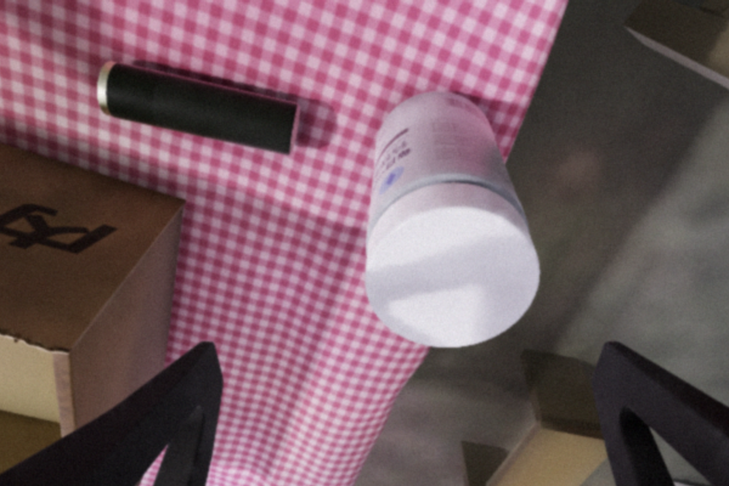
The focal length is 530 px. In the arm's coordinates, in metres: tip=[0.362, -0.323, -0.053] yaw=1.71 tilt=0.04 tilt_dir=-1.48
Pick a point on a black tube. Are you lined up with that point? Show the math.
Black tube: pixel (131, 100)
Spot straight below the gripper: (407, 284)
Offset right in the picture ≈ -0.105 m
Offset up in the picture ≈ 0.026 m
Picture right, in the arm's axes = (cos(yaw), sin(yaw)) = (cos(1.71), sin(1.71)) = (-0.139, 0.990)
Picture up, in the arm's axes = (-sin(yaw), cos(yaw)) = (-0.990, -0.139)
Move = offset right × picture right + offset up × picture up = -0.105 × (-0.139, 0.990) + 0.026 × (-0.990, -0.139) = (-0.011, -0.108) m
Goal = tip + move = (0.362, -0.323) + (-0.011, -0.108) = (0.351, -0.431) m
Distance to move = √((-0.011)² + (-0.108)²) = 0.109 m
Lined up (within 0.02 m)? 0.109 ≥ 0.02, so no
